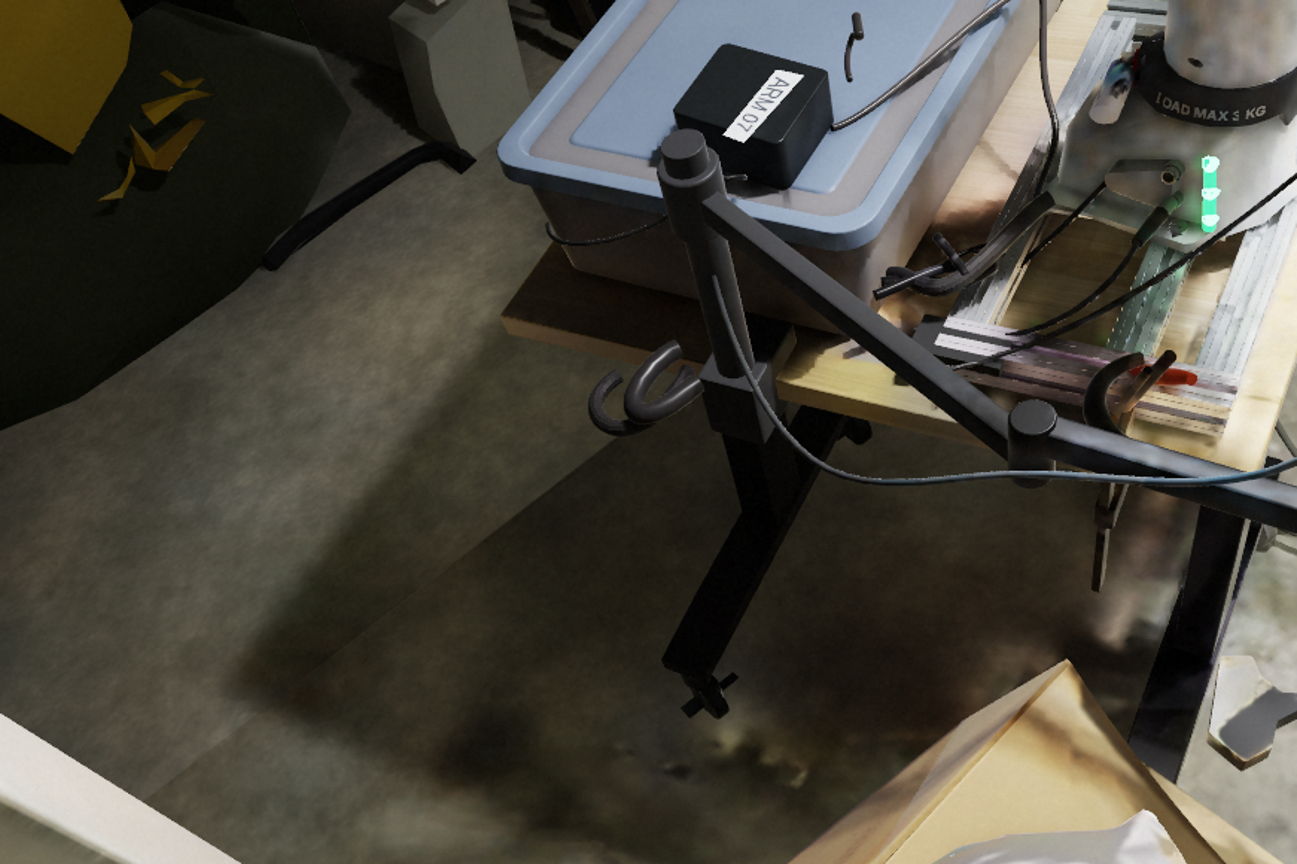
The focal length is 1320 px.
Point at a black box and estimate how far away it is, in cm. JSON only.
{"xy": [733, 109], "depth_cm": 114.5}
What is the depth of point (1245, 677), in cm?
80.0
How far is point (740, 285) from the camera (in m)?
1.24
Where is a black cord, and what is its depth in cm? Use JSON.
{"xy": [1014, 225], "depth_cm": 114.3}
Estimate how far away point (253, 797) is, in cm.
205.7
